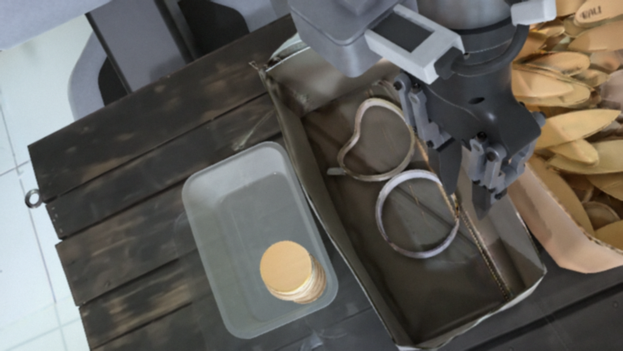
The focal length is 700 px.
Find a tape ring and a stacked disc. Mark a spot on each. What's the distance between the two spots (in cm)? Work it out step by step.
Tape ring: at (404, 177), depth ≈ 71.4 cm
Stacked disc: at (292, 274), depth ≈ 62.8 cm
Gap in the image plane ≈ 14.1 cm
Depth gap = 71.4 - 62.8 = 8.6 cm
Straight-line distance = √(gap in the image plane² + depth gap²) = √(14.1² + 8.6²) = 16.5 cm
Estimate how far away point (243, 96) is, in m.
0.793
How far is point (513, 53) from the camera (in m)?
0.244
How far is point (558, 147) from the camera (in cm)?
62.0
